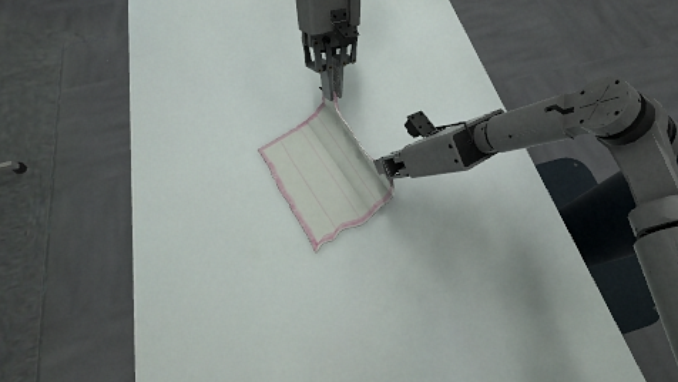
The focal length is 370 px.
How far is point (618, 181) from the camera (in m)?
0.67
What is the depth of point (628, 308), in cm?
104.4
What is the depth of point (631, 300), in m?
1.05
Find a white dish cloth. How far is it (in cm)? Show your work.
Location: (328, 203)
Edges: (283, 197), (361, 146)
Size in the image = sqrt((361 - 283)^2 + (197 - 146)^2) = 93 px
Physical size: about 17.0 cm
Distance from the camera = focal length * physical size / size in the image = 370 * 17.0 / 93 = 67.6 cm
